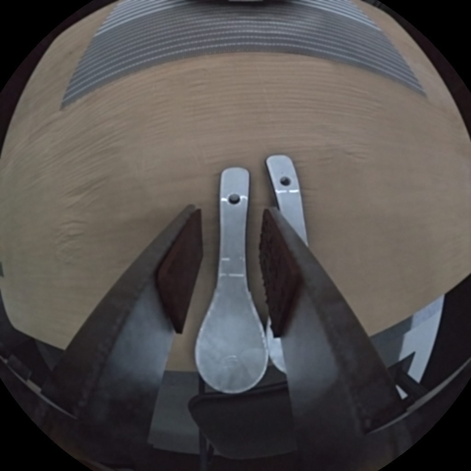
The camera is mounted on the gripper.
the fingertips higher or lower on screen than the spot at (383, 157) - Lower
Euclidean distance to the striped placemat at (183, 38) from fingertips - 19.1 cm
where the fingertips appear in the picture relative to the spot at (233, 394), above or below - Above
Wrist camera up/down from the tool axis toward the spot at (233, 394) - Down
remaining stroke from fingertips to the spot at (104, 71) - 8.4 cm
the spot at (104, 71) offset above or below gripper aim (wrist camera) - Up 13.9 cm
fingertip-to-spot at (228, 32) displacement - Left 0.5 cm / up 16.5 cm / forward 9.7 cm
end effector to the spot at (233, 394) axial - 5.3 cm
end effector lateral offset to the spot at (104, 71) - Left 12.9 cm
